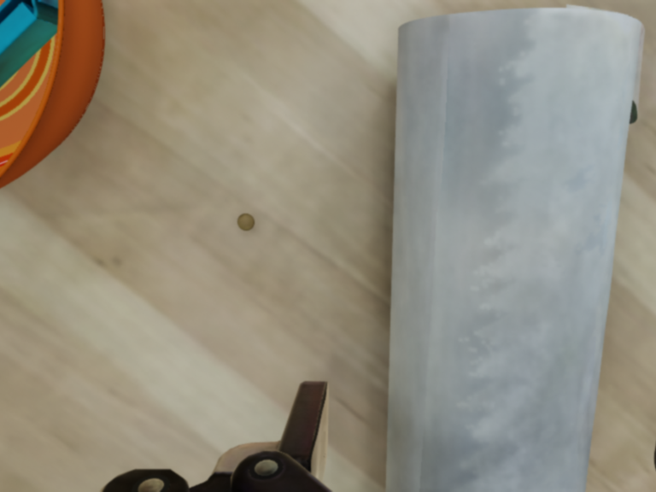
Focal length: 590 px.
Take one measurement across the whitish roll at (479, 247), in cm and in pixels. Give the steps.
Physical span ≈ 5.4 cm
Endpoints: (392, 245), (613, 251)
Apparent span = sqrt((613 - 392)^2 + (251 - 245)^2) = 221 px
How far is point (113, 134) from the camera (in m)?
0.18
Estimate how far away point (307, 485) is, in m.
0.10
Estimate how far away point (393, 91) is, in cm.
18.0
